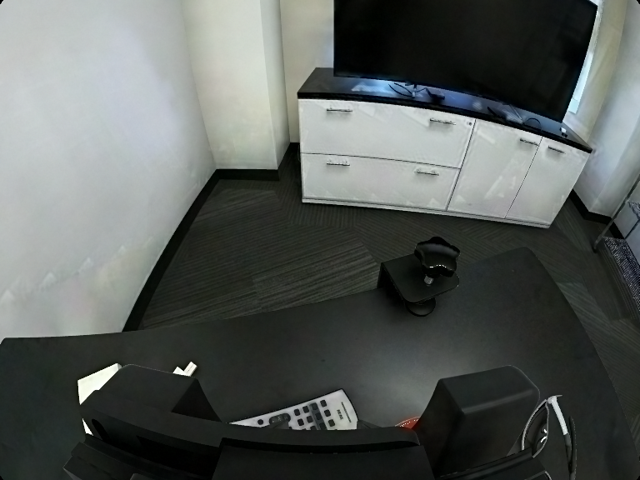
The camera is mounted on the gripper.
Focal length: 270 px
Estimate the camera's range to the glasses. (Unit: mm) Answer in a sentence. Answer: Seen from the camera, the glasses lie at a depth of 177 mm.
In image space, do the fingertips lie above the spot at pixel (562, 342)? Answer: No.
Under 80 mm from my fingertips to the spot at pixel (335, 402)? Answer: no
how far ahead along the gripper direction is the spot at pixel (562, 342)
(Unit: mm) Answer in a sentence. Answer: Looking down the gripper's axis, the fingertips are behind the spot at pixel (562, 342) by 119 mm.
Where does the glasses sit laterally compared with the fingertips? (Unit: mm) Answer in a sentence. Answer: Measured sideways from the fingers, the position of the glasses is 243 mm to the right.
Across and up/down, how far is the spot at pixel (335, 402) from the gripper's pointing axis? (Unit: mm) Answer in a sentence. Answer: The gripper should go 12 mm to the right and 65 mm down.
